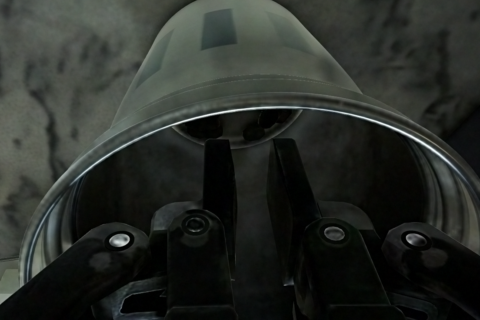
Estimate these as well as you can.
With the gripper as reference, the point at (10, 156) sits to the left.
The gap between the jaw tips and the point at (63, 85) is about 105 millimeters.
To center on the point at (441, 83), the arm must translate right.
Measured along the approach axis, the fingertips are short of the point at (10, 156) by 74 millimeters.
